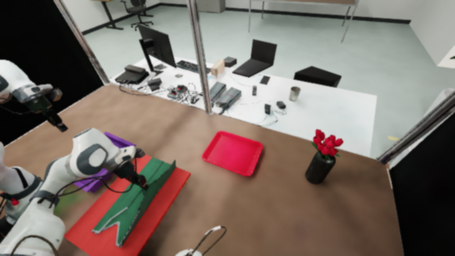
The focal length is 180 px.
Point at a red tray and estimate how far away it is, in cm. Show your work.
Position in the image: (229, 150)
Edge pixels: (209, 143), (258, 161)
Size in the image = sqrt((258 - 209)**2 + (161 - 143)**2) = 52 px
Physical size ~ 33.8 cm
Depth = focal length * physical size / size in the image = 180 * 33.8 / 52 = 117.0 cm
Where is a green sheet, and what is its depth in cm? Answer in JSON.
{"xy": [128, 203], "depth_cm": 88.9}
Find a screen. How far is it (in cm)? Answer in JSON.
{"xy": [150, 35], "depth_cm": 182.0}
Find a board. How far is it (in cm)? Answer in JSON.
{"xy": [95, 248], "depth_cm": 77.0}
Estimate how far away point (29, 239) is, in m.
0.415
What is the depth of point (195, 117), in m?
1.426
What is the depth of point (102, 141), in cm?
67.0
